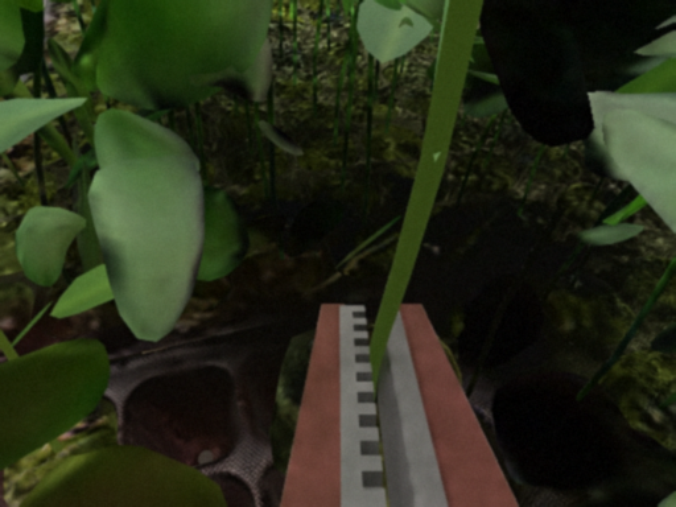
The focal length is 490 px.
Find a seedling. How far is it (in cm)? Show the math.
Position in the image: (50, 243)
Opposite edges: (26, 275), (61, 208)
Size in the image = sqrt((61 - 26)^2 + (275 - 208)^2) = 76 px
Actual size ≈ 2.1 cm
Depth = focal length * actual size / size in the image = 490 * 2.1 / 76 = 13.5 cm
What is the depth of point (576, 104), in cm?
8.1
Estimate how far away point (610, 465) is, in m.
0.161
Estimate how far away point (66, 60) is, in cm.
17.8
